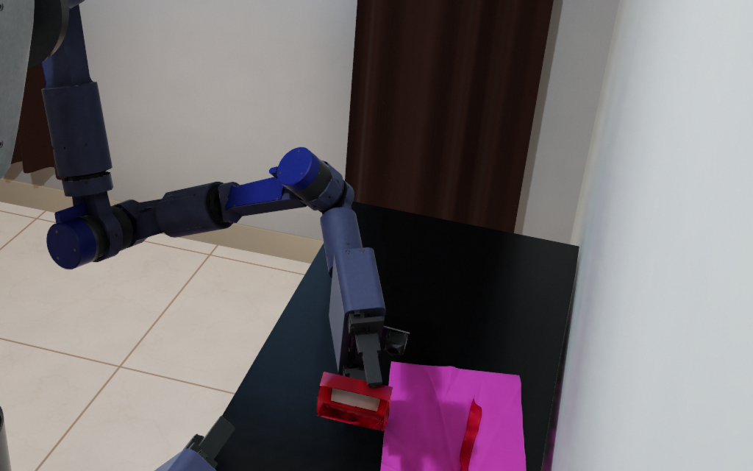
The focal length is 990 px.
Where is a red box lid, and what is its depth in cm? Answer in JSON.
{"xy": [345, 408], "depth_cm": 114.7}
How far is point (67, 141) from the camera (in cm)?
132.5
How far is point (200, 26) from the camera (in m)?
2.826
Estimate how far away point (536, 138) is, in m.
2.745
